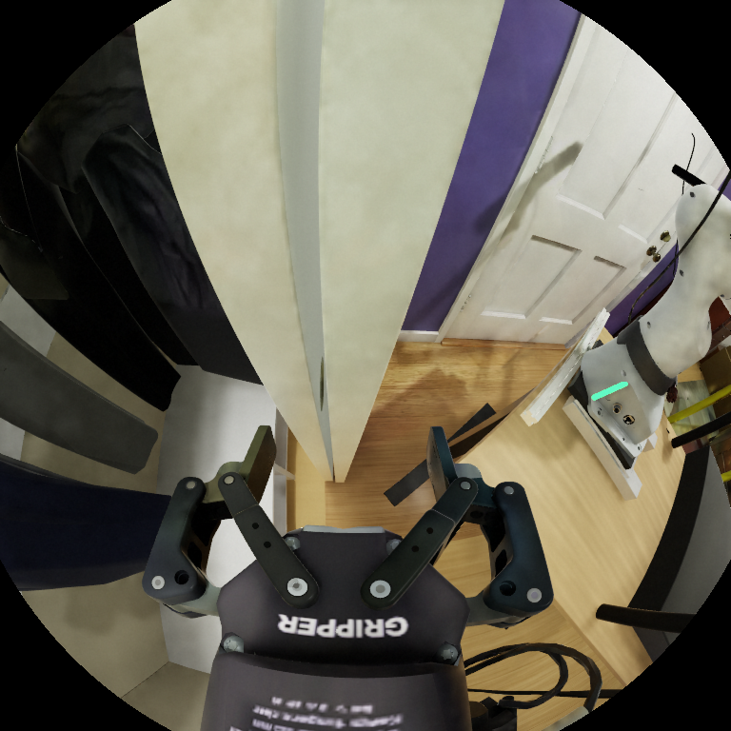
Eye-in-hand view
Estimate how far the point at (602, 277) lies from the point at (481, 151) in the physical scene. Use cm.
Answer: About 95.2 centimetres
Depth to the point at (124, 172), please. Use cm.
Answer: About 17.9 centimetres
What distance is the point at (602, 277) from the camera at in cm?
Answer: About 100.9 centimetres
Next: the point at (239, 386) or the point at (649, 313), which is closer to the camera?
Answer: The point at (649, 313)
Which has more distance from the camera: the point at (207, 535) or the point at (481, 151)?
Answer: The point at (481, 151)
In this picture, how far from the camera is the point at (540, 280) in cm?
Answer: About 107.3 centimetres
